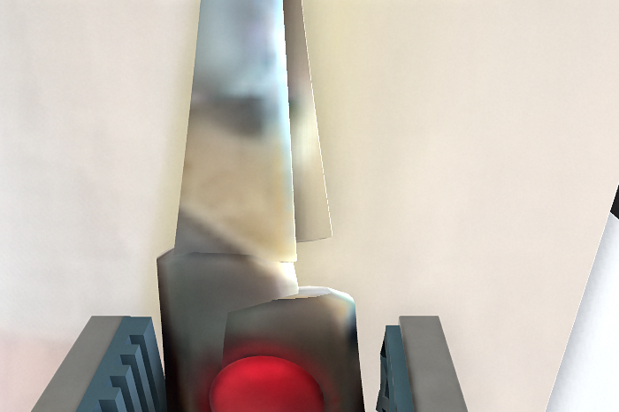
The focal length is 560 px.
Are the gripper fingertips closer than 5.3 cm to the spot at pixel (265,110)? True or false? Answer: true
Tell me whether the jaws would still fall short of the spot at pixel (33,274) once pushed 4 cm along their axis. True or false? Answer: true
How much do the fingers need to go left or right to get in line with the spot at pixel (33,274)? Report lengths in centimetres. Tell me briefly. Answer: Roughly 6.8 cm left.
